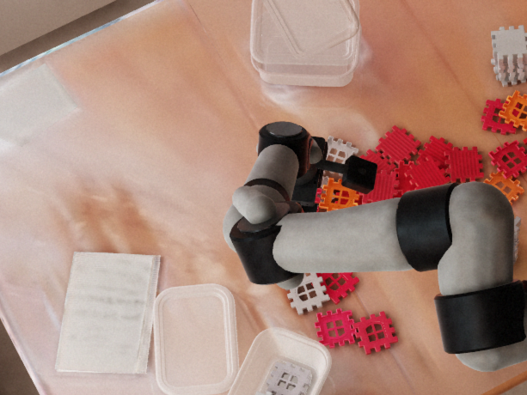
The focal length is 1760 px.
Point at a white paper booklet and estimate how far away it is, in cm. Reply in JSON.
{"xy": [110, 290], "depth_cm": 244.6}
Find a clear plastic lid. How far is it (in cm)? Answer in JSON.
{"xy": [204, 320], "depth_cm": 243.9}
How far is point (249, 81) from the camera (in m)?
2.601
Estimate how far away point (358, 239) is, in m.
1.875
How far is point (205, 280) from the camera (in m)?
2.465
